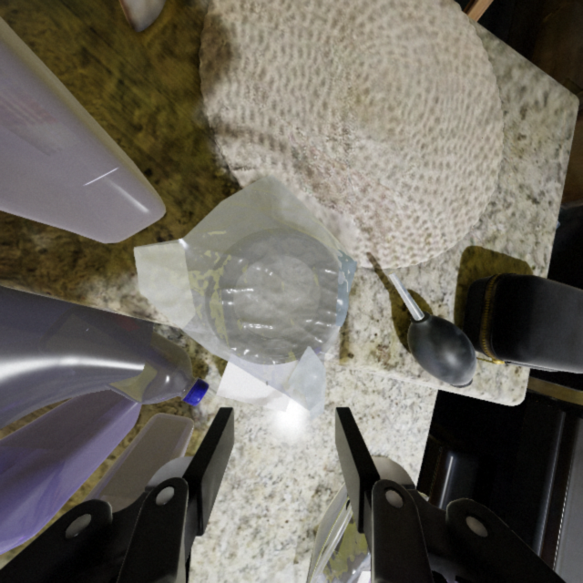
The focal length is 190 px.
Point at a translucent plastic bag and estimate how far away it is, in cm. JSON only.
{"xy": [244, 287], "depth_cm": 15.4}
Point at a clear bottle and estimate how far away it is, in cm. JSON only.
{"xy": [170, 381], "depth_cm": 22.3}
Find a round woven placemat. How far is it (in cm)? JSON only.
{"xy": [314, 71], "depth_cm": 19.7}
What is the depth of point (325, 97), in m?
0.199
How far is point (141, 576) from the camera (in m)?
0.040
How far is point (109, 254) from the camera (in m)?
0.162
